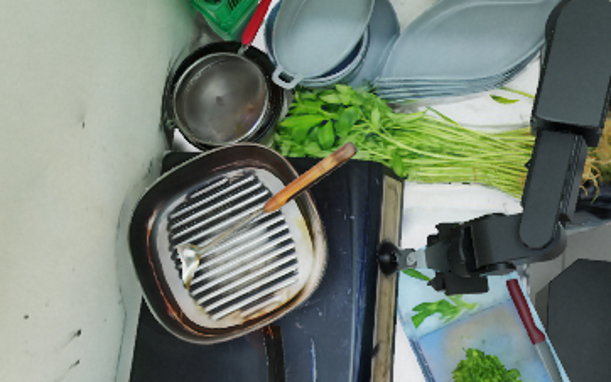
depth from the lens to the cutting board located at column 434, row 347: 109.8 cm
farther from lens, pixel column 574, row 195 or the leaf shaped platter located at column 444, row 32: The leaf shaped platter located at column 444, row 32
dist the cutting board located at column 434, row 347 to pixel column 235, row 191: 37.6 cm
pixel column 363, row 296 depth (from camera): 105.1 cm
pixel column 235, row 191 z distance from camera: 108.7 cm
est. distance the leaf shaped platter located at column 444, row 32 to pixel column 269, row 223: 42.6 cm
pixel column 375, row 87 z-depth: 114.8 cm
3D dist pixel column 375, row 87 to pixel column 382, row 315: 35.0 cm
